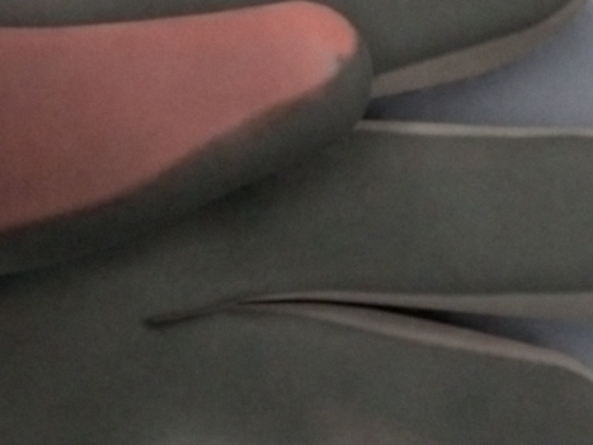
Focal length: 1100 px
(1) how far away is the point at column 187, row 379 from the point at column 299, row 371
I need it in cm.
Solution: About 1.6 centimetres
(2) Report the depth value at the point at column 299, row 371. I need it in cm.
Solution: About 15.5 centimetres
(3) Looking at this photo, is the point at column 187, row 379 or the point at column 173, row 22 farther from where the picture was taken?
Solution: The point at column 187, row 379
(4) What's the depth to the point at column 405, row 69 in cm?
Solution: About 15.0 centimetres
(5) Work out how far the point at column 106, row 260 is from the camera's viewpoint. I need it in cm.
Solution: About 15.6 centimetres
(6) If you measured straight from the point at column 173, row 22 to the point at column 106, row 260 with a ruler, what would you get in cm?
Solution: About 3.9 centimetres
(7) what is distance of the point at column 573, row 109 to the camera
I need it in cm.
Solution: About 17.1 centimetres
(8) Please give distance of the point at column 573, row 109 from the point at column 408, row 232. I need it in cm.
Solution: About 3.9 centimetres
